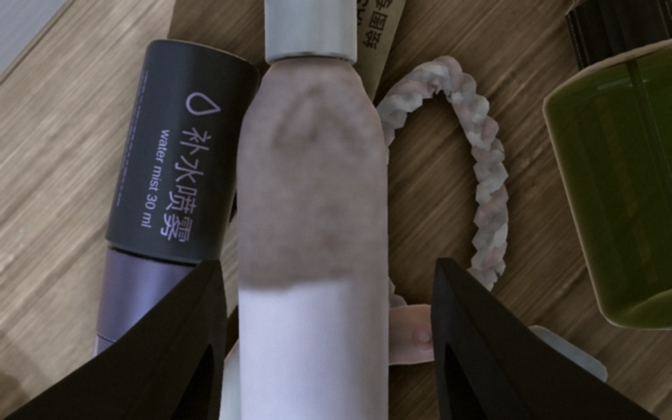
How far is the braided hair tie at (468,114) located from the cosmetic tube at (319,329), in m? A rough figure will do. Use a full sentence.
The 3D distance between the braided hair tie at (468,114) and the cosmetic tube at (319,329) comes to 0.06 meters.
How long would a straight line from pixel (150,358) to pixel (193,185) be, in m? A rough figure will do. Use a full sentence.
Pixel (150,358) and pixel (193,185) are 0.07 meters apart.
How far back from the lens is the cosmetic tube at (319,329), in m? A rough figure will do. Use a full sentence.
The cosmetic tube at (319,329) sits 0.15 meters from the camera.
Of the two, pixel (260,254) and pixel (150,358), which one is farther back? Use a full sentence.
Of pixel (260,254) and pixel (150,358), the more remote from the camera is pixel (260,254).
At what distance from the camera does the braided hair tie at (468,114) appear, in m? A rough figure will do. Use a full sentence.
From the viewpoint of this photo, the braided hair tie at (468,114) is 0.17 meters away.
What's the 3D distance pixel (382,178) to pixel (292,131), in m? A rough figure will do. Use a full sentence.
The segment joining pixel (382,178) and pixel (292,131) has a length of 0.02 meters.
